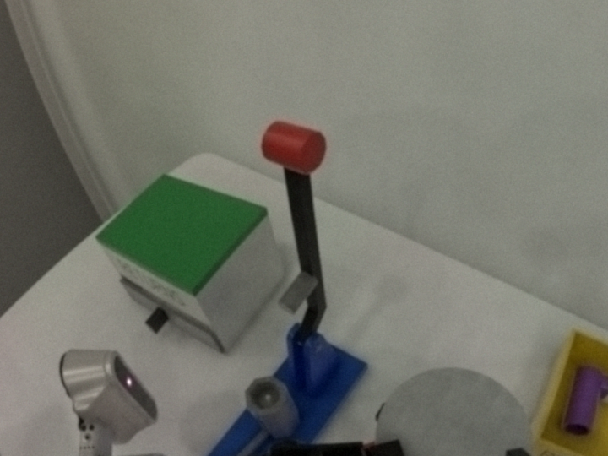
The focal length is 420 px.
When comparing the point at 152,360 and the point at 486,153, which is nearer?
the point at 486,153

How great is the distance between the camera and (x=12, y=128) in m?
1.336

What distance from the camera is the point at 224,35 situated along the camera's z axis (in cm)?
54.4

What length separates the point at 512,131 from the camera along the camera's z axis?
0.348 m

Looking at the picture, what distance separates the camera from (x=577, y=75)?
0.272m

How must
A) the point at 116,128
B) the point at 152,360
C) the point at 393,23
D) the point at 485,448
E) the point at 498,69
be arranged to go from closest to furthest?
the point at 485,448 → the point at 498,69 → the point at 393,23 → the point at 152,360 → the point at 116,128

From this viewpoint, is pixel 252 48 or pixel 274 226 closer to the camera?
pixel 252 48

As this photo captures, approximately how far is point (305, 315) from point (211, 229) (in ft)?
0.472

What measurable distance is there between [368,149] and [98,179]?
1447 mm

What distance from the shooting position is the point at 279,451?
7.76 inches

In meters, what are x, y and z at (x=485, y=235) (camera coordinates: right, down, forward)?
(0.208, 0.007, 0.448)

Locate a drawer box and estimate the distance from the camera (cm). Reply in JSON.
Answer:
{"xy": [181, 264], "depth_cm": 39.8}

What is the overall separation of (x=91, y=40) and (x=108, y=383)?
91.2 cm

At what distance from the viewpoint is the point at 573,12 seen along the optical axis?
243mm

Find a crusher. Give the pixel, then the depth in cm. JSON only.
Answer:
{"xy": [312, 372], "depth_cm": 36.0}

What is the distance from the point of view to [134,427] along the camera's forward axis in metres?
0.283

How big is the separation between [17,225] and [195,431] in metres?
1.572

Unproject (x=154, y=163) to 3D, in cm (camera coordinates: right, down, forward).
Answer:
(-38.7, -16.6, 102.3)

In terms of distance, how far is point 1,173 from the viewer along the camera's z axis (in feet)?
4.466
